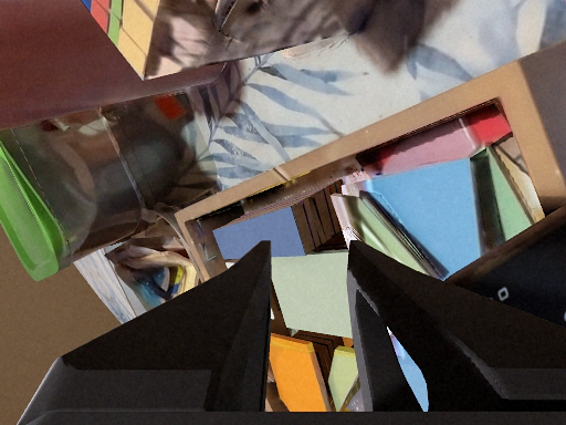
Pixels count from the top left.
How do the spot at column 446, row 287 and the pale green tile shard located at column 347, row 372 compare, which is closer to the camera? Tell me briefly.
the spot at column 446, row 287
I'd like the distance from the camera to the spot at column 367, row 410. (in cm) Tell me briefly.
The spot at column 367, row 410 sits about 10.0 cm away.
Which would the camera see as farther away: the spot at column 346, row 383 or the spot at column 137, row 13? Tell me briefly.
The spot at column 346, row 383, it's more distant.
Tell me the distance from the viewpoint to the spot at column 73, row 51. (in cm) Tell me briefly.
About 27.3 cm.
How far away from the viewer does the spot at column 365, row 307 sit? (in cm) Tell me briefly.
Approximately 11.0 cm.
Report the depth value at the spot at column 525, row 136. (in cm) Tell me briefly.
Approximately 15.7 cm.
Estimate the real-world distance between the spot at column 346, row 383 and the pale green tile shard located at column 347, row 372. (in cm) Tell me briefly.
I'd say 1.1 cm.
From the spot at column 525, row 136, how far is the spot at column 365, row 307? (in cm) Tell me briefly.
roughly 9.5 cm
